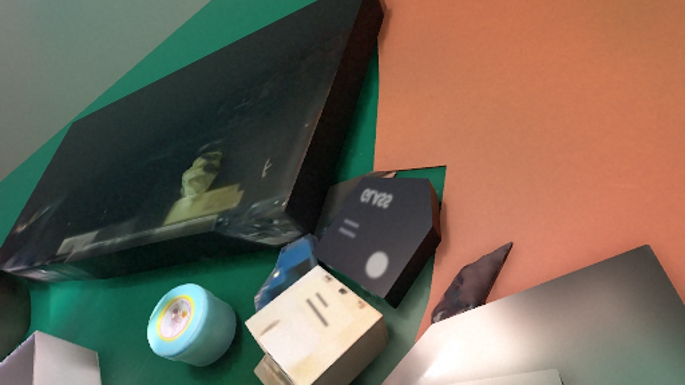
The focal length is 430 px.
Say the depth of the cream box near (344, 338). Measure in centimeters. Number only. 22.5
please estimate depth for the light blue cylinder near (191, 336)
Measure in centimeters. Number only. 27.4
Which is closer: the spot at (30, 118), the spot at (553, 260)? spot at (553, 260)
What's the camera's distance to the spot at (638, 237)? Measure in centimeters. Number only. 21.8
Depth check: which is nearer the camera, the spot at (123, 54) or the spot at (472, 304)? spot at (472, 304)
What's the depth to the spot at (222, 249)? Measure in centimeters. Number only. 33.3
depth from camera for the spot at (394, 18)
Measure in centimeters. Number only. 42.1
